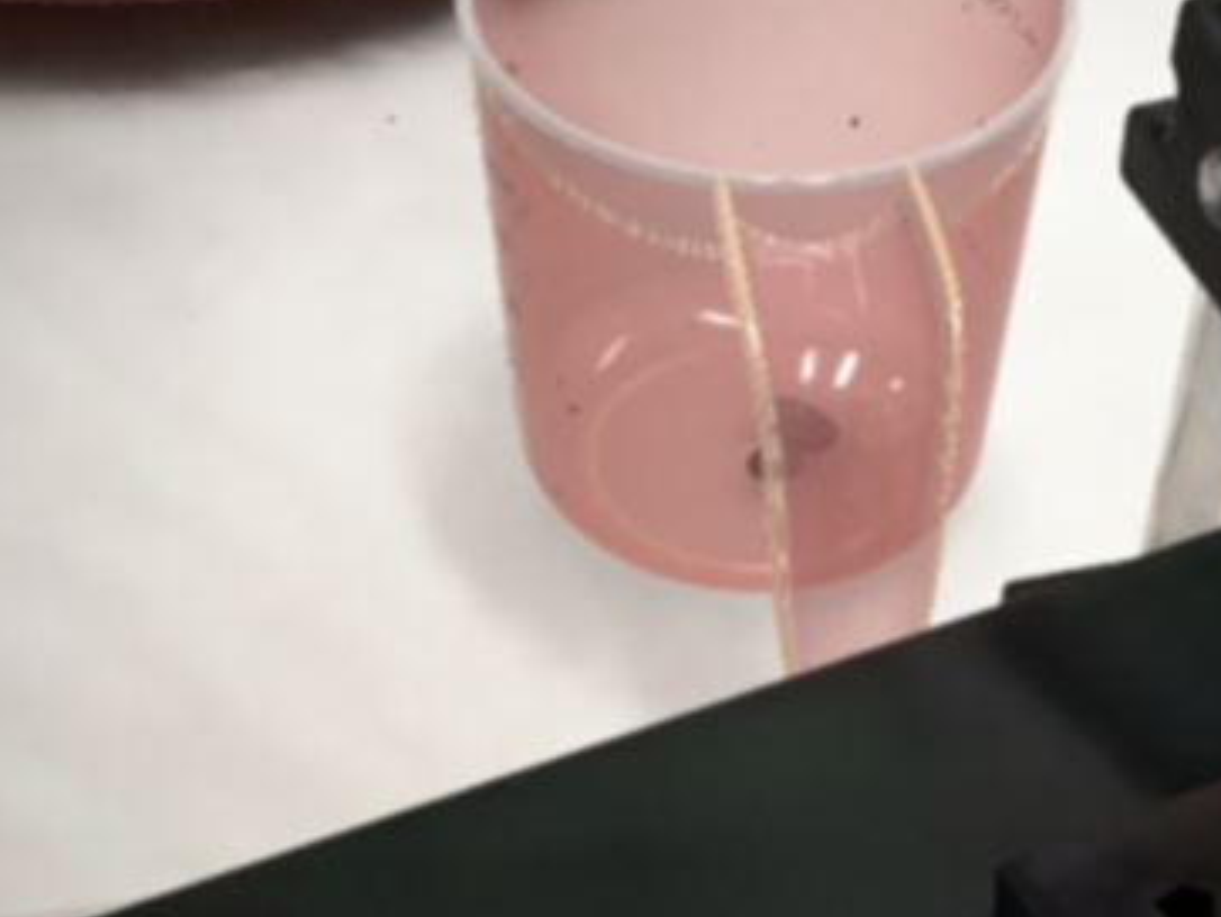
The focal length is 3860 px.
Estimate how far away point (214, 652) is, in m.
0.537
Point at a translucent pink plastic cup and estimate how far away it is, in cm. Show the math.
Location: (844, 247)
Endpoints: (486, 174), (1014, 294)
Size in pixels = √((1014 - 486)² + (294 - 174)²) = 541 px
True size ≈ 7.3 cm
Depth = focal length · true size / size in pixels = 3860 · 7.3 / 541 = 52.1 cm
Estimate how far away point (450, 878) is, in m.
0.351
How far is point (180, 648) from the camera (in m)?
0.538
